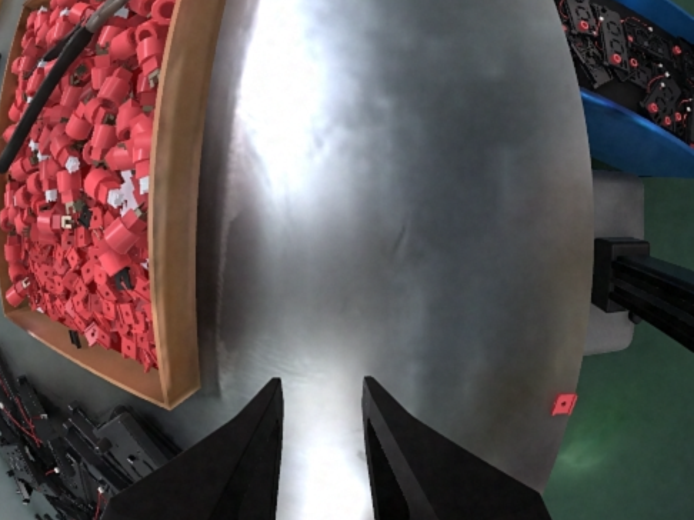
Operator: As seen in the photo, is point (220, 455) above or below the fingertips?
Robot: Point (220, 455) appears below the fingertips in the photo.
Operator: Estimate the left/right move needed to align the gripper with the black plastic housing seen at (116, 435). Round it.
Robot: It comes to 16 cm to the left.
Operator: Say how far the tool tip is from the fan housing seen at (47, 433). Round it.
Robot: It measures 33 cm.
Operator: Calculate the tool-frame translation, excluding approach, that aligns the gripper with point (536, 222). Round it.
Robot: It's 10 cm to the right and 5 cm up.
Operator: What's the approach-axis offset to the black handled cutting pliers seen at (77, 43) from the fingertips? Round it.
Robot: 8 cm ahead.
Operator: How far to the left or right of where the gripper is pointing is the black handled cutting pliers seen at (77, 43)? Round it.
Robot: That's 15 cm to the left.
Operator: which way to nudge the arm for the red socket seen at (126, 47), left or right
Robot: Left, that's it.
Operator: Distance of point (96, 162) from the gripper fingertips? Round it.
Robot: The gap is 18 cm.
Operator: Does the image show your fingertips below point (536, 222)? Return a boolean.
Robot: True.
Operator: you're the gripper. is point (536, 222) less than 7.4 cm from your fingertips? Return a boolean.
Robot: false
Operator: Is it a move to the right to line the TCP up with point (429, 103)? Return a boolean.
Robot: true
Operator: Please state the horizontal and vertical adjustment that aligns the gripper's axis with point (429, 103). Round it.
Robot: In the tool frame, pointing the fingers straight at point (429, 103) calls for a shift of 5 cm to the right and 10 cm up.
